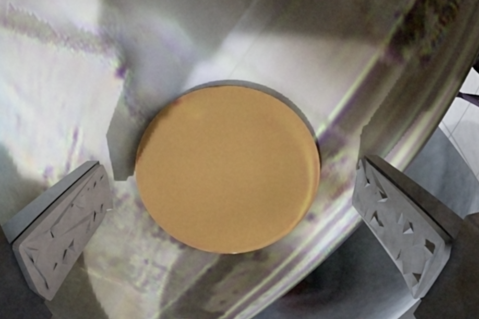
**Question:** How far away from the viewer does the tan disc seen at (240, 142) sit (inches)?
**Answer:** 2.9 inches

**Question:** Is the breadth of the tan disc seen at (240, 142) smaller than 1.6 inches?
**Answer:** No

